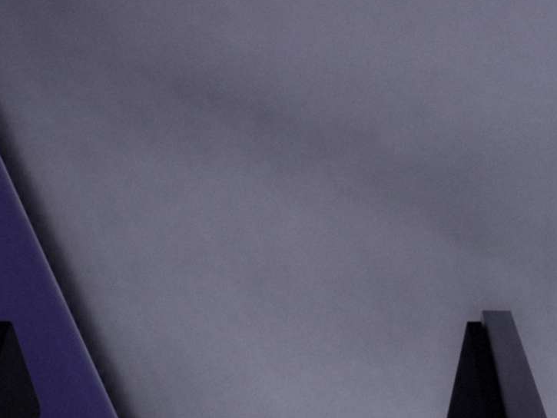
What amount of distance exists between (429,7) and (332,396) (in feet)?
0.282

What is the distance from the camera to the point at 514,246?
156mm

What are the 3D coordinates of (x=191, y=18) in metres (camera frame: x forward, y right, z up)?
(0.184, -0.018, 0.040)

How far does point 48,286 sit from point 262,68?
0.264 ft

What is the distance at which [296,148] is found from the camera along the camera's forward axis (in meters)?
0.177

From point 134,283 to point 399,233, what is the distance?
0.252 feet

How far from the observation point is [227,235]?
0.636 ft

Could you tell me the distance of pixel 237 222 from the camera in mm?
191

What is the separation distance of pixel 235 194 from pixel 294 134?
0.022 m

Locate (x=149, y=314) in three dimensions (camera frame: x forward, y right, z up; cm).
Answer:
(21.5, -3.2, -2.6)

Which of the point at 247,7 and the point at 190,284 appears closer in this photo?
the point at 247,7

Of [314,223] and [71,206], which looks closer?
[314,223]

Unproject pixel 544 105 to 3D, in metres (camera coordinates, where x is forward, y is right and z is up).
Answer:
(0.146, 0.045, 0.018)

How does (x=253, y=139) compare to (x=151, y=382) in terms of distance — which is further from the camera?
(x=151, y=382)

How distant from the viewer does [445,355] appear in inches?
6.68

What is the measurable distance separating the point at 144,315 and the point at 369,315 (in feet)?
0.214

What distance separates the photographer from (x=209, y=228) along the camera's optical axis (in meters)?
0.196

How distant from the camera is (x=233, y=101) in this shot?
18.3cm

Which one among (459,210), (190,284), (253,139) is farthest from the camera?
(190,284)

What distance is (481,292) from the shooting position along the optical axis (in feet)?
0.531

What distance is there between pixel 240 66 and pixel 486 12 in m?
0.054

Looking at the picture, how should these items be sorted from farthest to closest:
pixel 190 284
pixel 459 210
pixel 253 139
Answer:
pixel 190 284, pixel 253 139, pixel 459 210

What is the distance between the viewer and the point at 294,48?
0.171 metres
